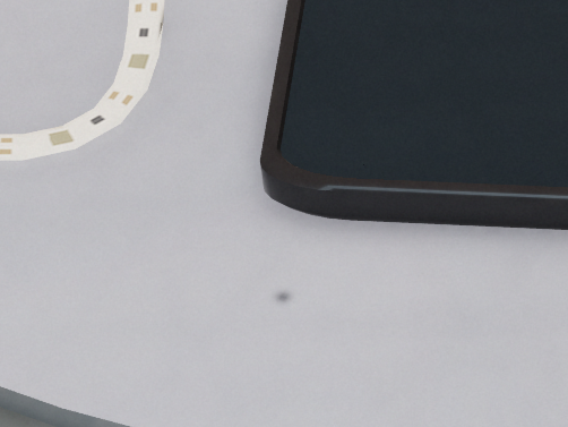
the black smartphone at (480, 66) camera distance	575 mm
the spot at pixel (198, 271) camera distance	554 mm
the spot at pixel (119, 296) camera distance	551 mm
